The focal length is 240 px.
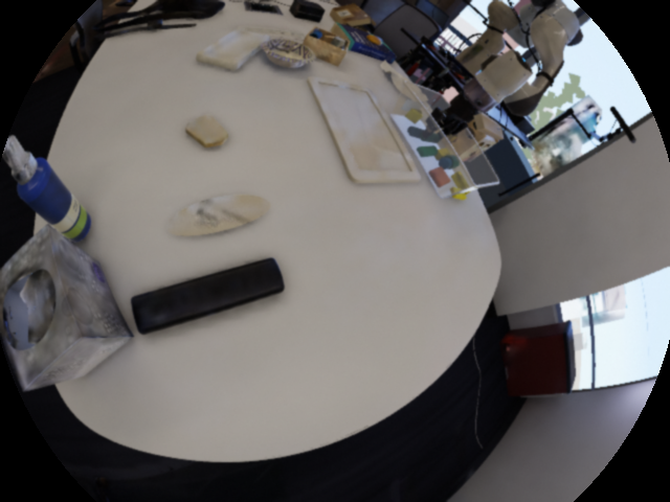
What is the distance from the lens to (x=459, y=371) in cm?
137.5

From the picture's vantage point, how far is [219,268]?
0.288 m

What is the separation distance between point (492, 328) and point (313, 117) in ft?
6.910

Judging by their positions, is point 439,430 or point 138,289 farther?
point 439,430

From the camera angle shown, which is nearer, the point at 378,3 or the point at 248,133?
the point at 248,133

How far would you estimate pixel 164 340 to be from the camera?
22.8 centimetres

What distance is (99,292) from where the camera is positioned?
0.173 metres

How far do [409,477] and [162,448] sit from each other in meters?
1.579

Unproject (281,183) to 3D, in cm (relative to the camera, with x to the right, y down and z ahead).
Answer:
(-8.7, -10.9, 36.8)

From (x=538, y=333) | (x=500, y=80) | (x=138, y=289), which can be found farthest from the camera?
(x=538, y=333)

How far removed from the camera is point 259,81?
0.427 metres

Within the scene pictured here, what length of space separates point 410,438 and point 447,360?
114.8 centimetres

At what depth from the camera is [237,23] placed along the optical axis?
0.486 meters

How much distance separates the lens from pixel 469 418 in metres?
1.294

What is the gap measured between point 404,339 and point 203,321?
0.312m

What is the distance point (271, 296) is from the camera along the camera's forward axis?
0.308 metres

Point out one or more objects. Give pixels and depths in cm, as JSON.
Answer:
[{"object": "tissue box", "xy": [76, 303], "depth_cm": 11.3}, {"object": "white rectangular lid", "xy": [357, 145], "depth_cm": 46.9}, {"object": "clear plastic container", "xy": [442, 159], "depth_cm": 49.7}, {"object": "blue spray bottle", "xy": [77, 217], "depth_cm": 17.5}, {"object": "black box", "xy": [309, 12], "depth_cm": 62.6}, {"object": "black bar", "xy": [216, 298], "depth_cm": 25.5}]

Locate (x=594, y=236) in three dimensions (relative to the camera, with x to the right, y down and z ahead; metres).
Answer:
(1.630, -0.089, 0.858)
